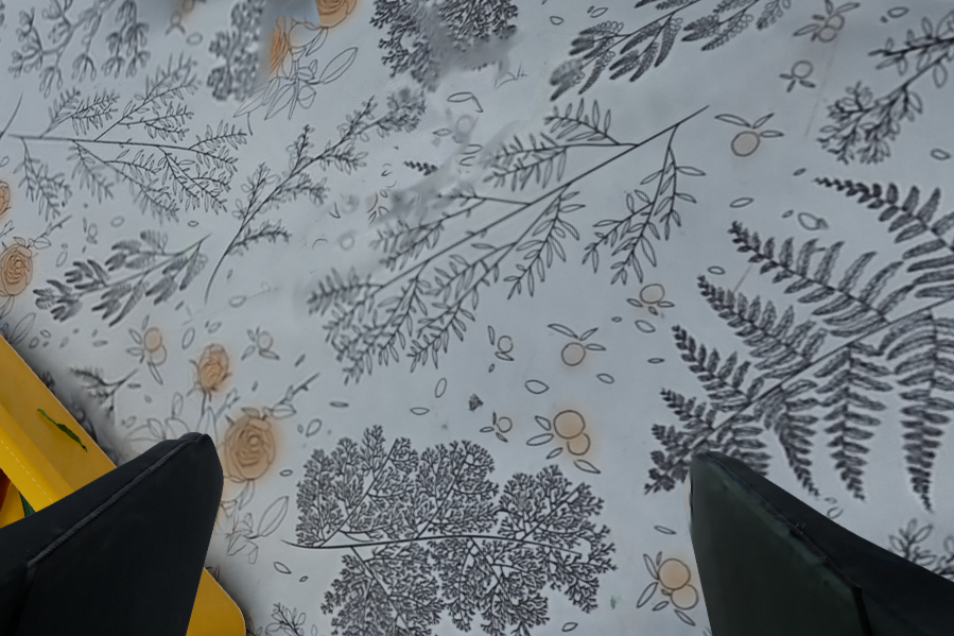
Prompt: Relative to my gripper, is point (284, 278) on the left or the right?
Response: left

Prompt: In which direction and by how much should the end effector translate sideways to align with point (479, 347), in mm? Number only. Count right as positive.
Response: +4

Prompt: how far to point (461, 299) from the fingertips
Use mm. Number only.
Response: 222

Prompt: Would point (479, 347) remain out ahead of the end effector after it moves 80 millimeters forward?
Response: Yes.

